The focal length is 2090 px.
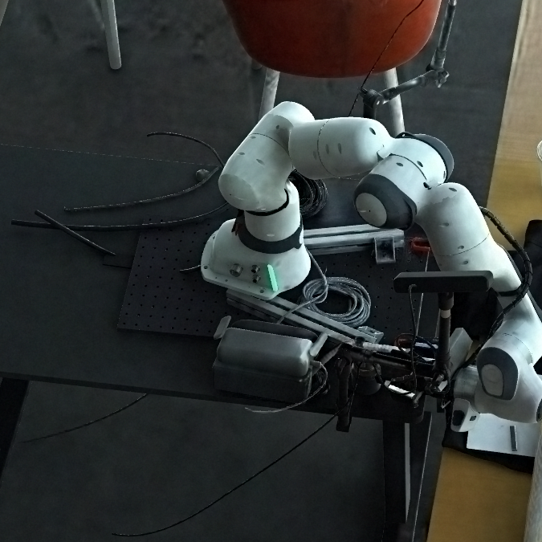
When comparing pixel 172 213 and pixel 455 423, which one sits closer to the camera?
pixel 455 423

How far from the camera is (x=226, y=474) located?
5.090 metres

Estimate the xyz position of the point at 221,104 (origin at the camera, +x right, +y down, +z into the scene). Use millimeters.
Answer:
(-140, -466, 5859)

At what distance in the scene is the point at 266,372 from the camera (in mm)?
4115

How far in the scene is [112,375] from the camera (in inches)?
166.32

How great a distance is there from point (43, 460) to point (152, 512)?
0.319m

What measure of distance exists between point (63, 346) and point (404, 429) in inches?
32.20

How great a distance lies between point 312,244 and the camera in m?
4.343

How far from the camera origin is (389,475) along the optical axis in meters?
4.766

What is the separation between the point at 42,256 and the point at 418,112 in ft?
5.513

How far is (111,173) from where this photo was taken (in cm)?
456.5

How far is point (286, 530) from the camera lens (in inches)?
196.07

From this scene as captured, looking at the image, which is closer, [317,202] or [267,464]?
[317,202]

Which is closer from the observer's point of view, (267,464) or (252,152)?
(252,152)

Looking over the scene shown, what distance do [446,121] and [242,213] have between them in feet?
5.519

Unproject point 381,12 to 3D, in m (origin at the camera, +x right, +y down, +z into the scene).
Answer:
(0.271, -0.633, 5.116)

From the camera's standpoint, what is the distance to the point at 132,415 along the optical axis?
521.6 centimetres
